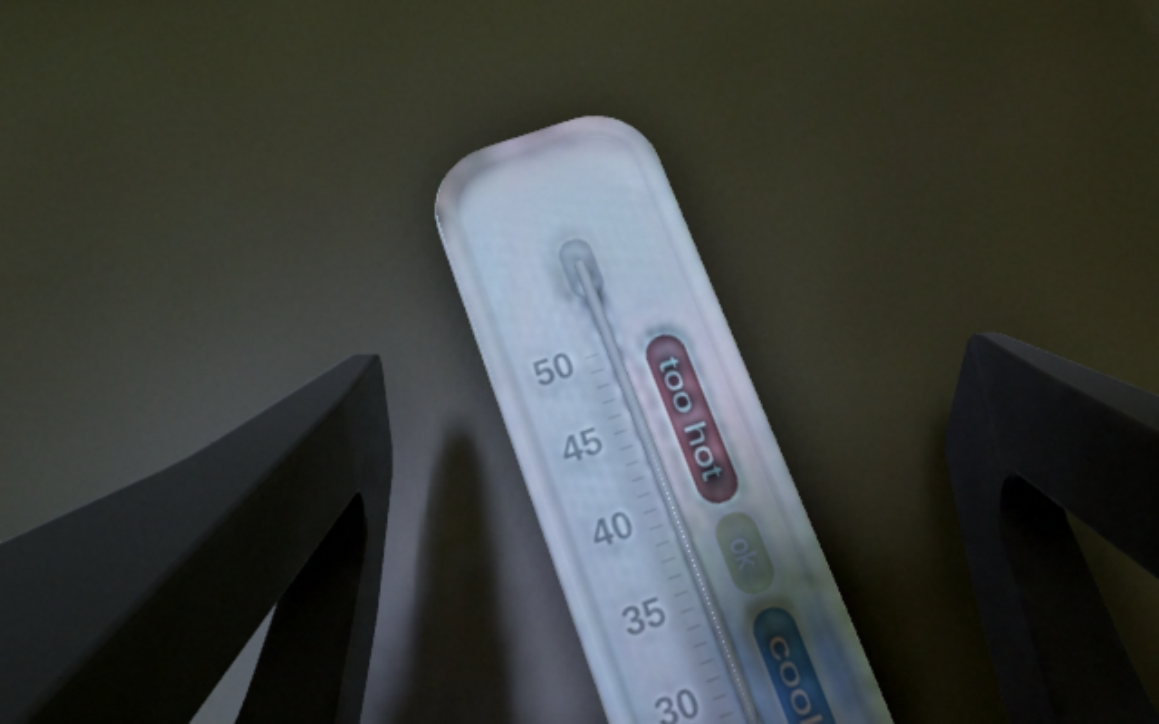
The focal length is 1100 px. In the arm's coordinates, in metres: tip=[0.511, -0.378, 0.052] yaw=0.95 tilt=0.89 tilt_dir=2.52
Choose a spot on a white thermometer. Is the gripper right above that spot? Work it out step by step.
White thermometer: pixel (535, 238)
Going straight down, the gripper lands at: (655, 439)
Error right in the picture ≈ -0.015 m
Error up in the picture ≈ 0.026 m
Picture right, in the arm's axes = (cos(yaw), sin(yaw)) = (cos(0.95), sin(0.95)) = (0.582, 0.813)
Picture up, in the arm's axes = (-sin(yaw), cos(yaw)) = (-0.813, 0.582)
Move = error right × picture right + error up × picture up = -0.015 × (0.582, 0.813) + 0.026 × (-0.813, 0.582) = (-0.030, 0.003) m
Goal = tip + move = (0.511, -0.378) + (-0.030, 0.003) = (0.481, -0.375) m
Length of the move = √((-0.030)² + 0.003²) = 0.030 m
Lined up (within 0.02 m)? 0.030 ≥ 0.02, so no
